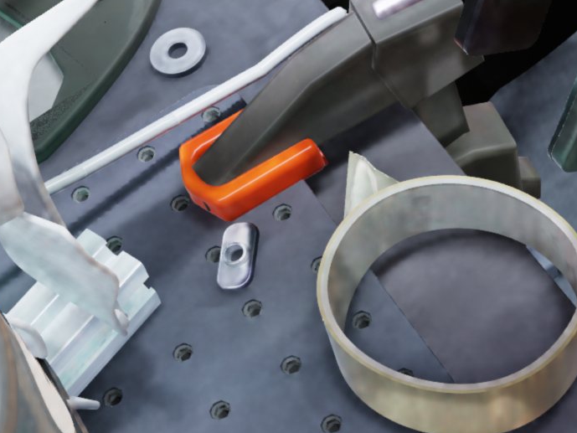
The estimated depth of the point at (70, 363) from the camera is twenty-five inches.
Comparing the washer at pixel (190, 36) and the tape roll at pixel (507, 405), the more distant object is the washer.
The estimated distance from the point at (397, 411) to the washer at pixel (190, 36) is seven inches.
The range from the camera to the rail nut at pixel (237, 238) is twenty-six inches.
